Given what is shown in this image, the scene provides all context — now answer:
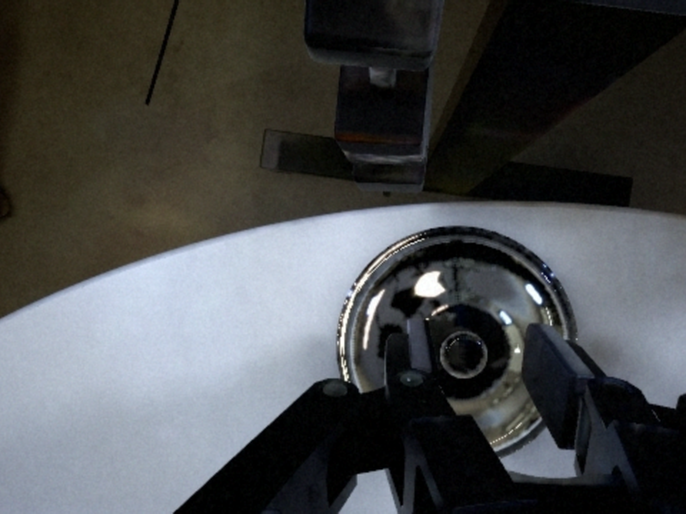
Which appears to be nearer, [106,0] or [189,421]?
[189,421]

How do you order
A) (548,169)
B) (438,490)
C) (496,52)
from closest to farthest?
(438,490) → (496,52) → (548,169)

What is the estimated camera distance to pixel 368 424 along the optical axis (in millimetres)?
110

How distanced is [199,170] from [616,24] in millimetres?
818

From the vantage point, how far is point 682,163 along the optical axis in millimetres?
890

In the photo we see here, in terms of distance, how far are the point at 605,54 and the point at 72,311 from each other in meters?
0.302

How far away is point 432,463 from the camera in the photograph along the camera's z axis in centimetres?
8.2

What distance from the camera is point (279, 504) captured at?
0.085 meters

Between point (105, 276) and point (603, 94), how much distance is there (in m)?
0.957

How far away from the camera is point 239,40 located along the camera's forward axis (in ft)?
3.095

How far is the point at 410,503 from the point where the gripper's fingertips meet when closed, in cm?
7.6

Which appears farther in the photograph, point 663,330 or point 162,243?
point 162,243

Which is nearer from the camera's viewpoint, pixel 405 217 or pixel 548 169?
pixel 405 217

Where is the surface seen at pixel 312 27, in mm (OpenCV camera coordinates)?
(-4, -27, 58)

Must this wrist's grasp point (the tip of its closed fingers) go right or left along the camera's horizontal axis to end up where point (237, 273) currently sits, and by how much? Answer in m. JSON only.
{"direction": "left", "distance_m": 0.085}

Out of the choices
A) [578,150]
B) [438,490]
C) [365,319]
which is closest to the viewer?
[438,490]

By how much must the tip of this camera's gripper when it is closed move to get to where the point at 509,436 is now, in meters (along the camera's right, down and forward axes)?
(0.019, 0.038, 0.022)

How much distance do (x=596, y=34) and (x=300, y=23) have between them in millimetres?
781

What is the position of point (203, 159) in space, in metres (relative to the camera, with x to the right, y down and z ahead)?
(-0.263, -0.186, 0.950)

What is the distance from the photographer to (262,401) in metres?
0.200

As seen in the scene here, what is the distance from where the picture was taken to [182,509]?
0.079 metres

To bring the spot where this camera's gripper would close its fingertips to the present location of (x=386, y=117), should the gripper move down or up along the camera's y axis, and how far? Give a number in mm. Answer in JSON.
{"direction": "up", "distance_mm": 63}

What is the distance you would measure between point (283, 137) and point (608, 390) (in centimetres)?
81.6

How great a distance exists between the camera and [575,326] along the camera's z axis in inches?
7.46

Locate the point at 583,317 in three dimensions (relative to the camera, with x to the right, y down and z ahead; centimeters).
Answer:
(9.5, 2.4, 19.1)

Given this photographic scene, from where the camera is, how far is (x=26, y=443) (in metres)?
0.207

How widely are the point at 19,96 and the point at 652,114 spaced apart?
1.195 m
